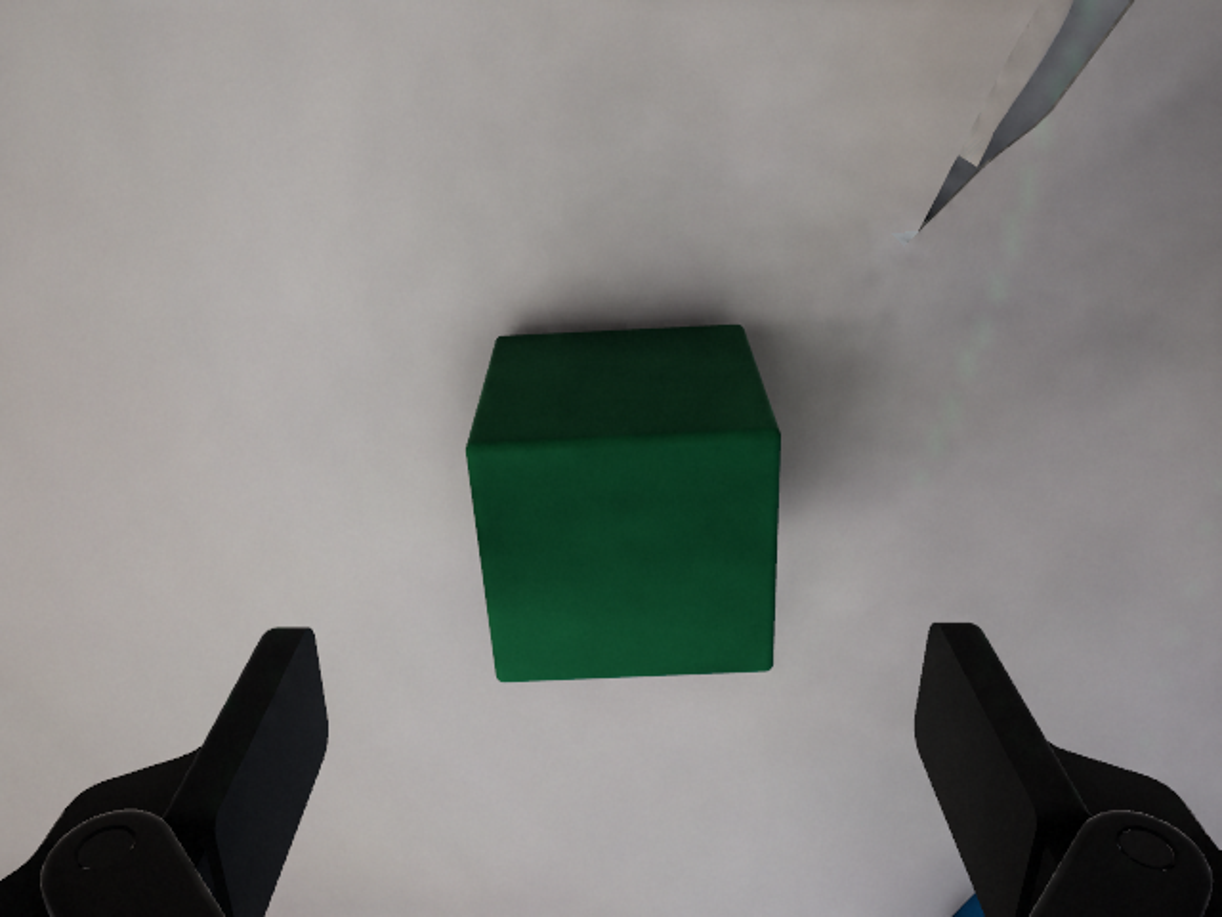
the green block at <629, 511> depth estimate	0.160 metres
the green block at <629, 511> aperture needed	0.049 metres
